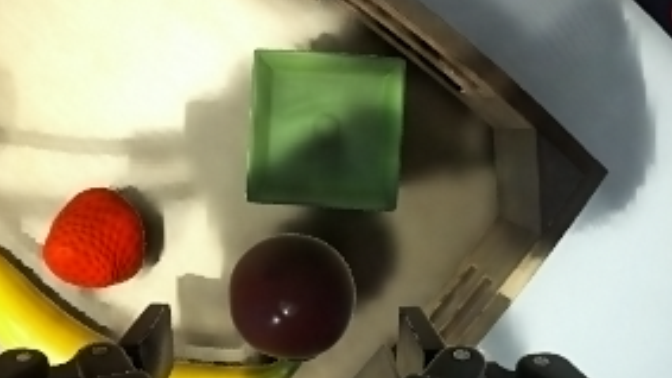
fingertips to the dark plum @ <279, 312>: 2.6 cm
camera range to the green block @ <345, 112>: 18.1 cm
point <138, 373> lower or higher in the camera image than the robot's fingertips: lower
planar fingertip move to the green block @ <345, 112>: right: 2.1 cm, up: 6.8 cm
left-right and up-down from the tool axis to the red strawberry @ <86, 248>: left: 8.0 cm, up: 1.8 cm
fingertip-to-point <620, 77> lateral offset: right: 17.2 cm
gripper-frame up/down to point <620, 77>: up: 9.6 cm
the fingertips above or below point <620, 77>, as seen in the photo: below
